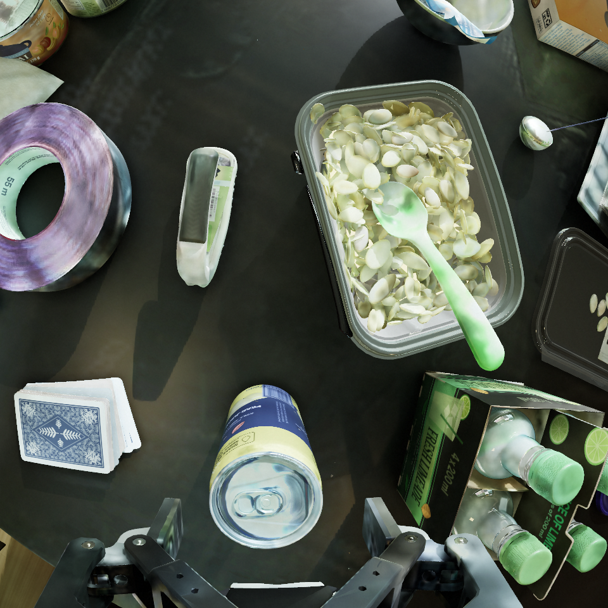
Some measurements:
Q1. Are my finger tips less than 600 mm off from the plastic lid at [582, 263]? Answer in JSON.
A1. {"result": true}

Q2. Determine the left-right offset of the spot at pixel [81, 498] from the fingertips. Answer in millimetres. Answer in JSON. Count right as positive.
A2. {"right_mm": -173}

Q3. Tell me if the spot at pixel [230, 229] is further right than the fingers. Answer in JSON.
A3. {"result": false}

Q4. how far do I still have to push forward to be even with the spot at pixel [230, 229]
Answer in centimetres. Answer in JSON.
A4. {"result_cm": 13.9}

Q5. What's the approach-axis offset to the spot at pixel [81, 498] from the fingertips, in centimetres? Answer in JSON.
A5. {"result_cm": 13.8}

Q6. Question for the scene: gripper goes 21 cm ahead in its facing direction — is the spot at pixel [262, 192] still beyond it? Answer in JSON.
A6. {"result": false}

